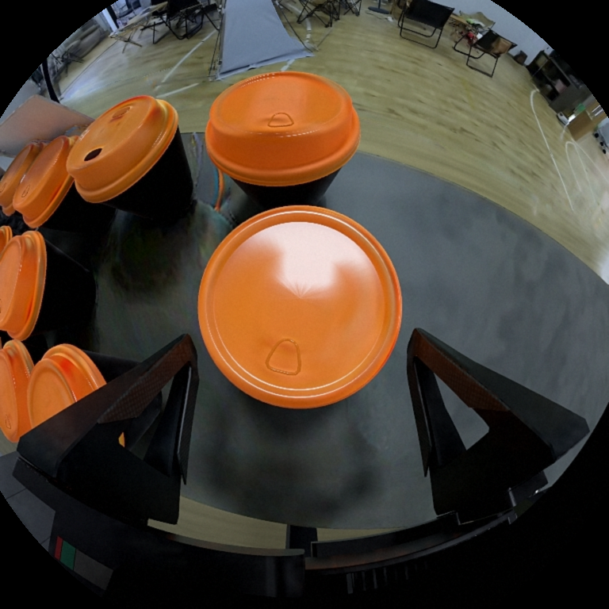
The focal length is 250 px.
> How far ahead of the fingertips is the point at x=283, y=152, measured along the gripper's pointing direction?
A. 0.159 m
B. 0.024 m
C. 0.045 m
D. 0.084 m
C
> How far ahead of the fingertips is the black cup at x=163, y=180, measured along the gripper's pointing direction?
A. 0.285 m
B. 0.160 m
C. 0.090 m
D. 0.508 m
C
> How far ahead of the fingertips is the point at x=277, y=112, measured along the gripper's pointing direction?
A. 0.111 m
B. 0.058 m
B
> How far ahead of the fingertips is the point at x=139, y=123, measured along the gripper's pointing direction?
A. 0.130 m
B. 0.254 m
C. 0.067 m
C
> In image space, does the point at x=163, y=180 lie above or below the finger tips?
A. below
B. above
B
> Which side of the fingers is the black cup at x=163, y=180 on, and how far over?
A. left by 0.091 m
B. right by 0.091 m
A
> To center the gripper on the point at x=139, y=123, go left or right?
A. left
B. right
A
